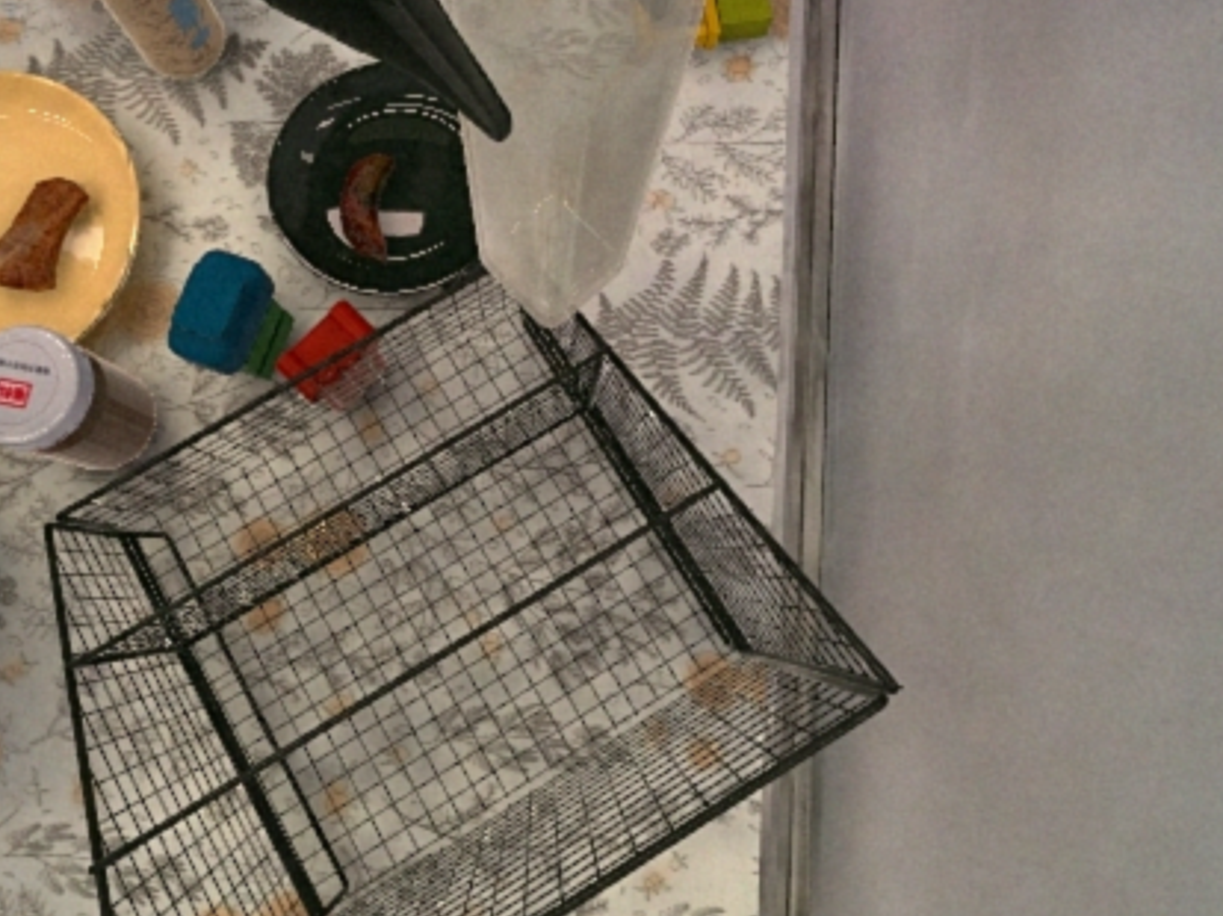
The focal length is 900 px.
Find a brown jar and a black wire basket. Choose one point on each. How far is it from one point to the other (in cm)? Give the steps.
Brown jar: at (107, 444), depth ≈ 48.8 cm
Black wire basket: at (843, 678), depth ≈ 30.9 cm
Offset across the image ≈ 34.0 cm
Depth offset = 48.8 - 30.9 = 17.9 cm
Distance = √(offset across the image² + depth offset²) = √(34.0² + 17.9²) = 38.4 cm
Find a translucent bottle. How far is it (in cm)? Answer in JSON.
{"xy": [577, 16], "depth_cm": 17.5}
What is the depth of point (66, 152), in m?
0.56
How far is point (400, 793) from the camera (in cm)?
48.6
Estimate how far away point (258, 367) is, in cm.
51.6
